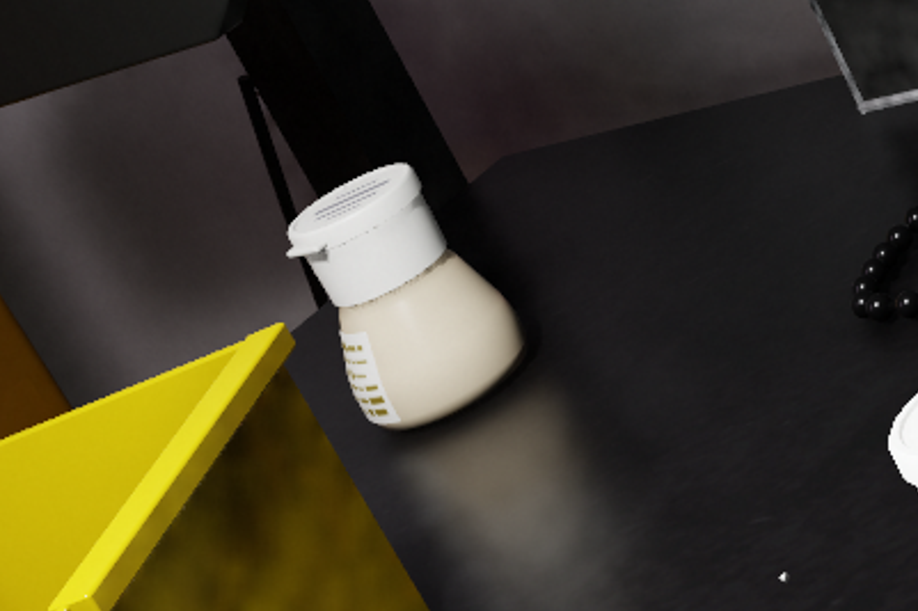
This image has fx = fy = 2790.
> How wide is the cream container near (440, 374) where the fingers would close on it?
4.9 centimeters
